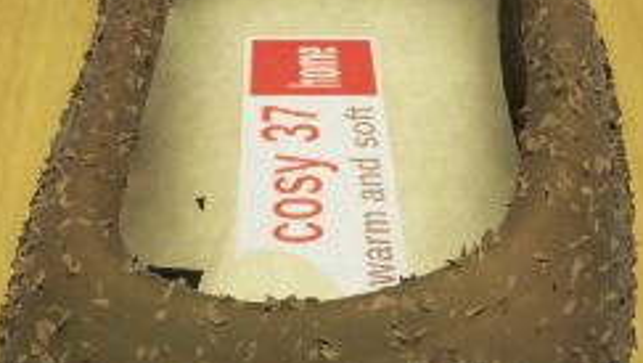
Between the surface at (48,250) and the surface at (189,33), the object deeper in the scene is the surface at (189,33).
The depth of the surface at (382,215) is 16.1 centimeters.
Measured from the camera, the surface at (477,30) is 19.4 centimeters away.
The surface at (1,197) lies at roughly 18.5 centimeters from the camera.
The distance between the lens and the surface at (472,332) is 7.9 centimeters.
